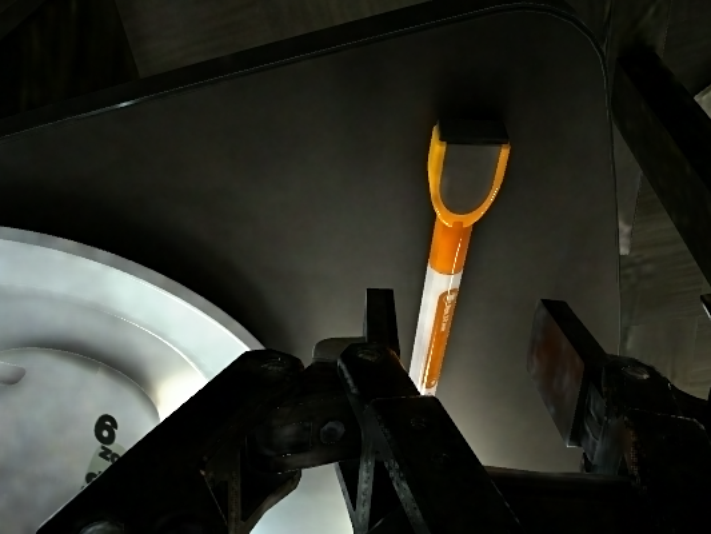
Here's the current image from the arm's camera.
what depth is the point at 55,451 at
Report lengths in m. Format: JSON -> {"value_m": 0.185}
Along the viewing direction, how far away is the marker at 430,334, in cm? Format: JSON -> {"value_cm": 19.6}
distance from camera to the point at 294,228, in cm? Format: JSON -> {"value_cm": 18.2}
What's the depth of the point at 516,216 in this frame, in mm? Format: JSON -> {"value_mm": 177}
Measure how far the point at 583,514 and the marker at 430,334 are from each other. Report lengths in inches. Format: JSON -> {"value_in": 4.3}
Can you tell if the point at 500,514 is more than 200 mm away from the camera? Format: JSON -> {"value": false}
